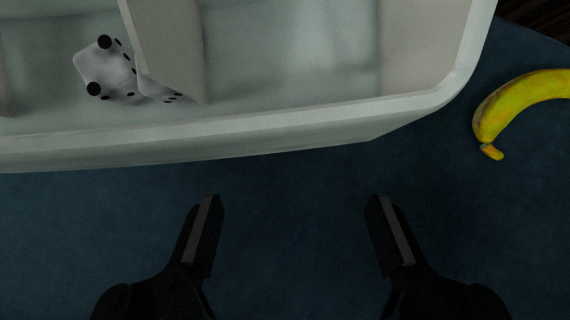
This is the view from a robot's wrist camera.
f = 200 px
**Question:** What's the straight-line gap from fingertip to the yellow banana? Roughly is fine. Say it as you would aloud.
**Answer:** Twenty-nine centimetres

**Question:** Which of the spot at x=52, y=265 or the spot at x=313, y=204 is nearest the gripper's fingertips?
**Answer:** The spot at x=313, y=204

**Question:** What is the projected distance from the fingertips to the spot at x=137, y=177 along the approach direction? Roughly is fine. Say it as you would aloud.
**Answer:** Ten centimetres

